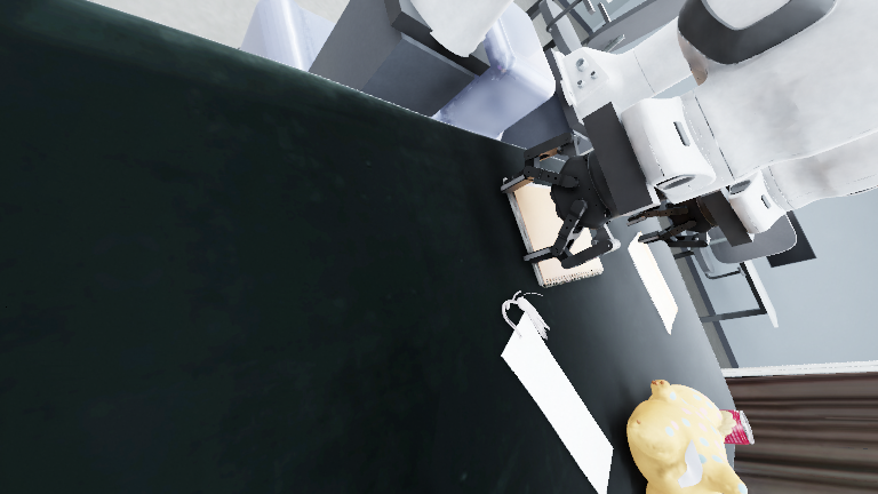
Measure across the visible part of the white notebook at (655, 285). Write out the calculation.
Physical size ≈ 21.1 cm
Edges: (633, 239), (673, 321)
Size in the image = sqrt((673 - 633)^2 + (321 - 239)^2) = 91 px
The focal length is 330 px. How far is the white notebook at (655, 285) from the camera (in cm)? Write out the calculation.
Distance = focal length * physical size / size in the image = 330 * 21.1 / 91 = 76.5 cm
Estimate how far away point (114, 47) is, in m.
0.189
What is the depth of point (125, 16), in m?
0.198
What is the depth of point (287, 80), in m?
0.263
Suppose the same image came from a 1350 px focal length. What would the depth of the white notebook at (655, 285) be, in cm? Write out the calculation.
Distance = focal length * physical size / size in the image = 1350 * 21.1 / 91 = 313.0 cm
